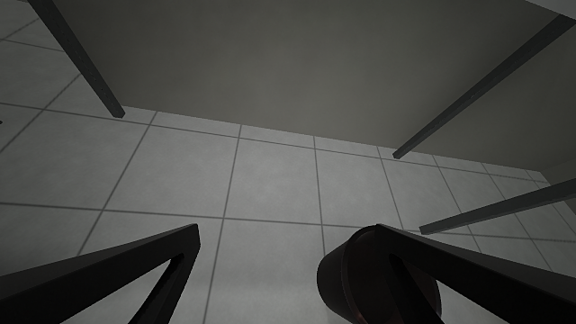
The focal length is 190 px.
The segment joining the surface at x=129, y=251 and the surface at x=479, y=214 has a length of 38in.
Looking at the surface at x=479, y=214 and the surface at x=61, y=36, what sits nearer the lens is the surface at x=61, y=36.
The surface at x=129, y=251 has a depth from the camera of 2in.
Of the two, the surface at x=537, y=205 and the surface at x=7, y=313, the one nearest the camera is the surface at x=7, y=313.
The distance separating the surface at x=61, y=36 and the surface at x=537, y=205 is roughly 59in.
